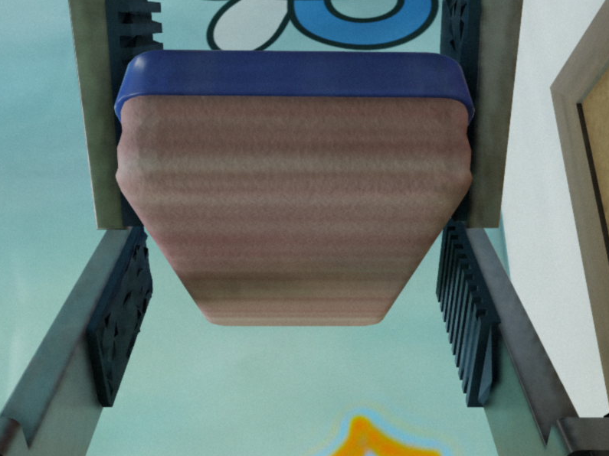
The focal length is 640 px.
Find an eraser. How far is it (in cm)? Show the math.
Pixel: (302, 188)
Edge pixels: (119, 187), (468, 187)
Size in pixels = 468 - 119 = 349 px
Physical size ≈ 5.1 cm
Depth = focal length · physical size / size in pixels = 640 · 5.1 / 349 = 9.4 cm
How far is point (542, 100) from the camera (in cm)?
37.8
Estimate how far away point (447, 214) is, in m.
0.102
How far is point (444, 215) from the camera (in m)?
0.102
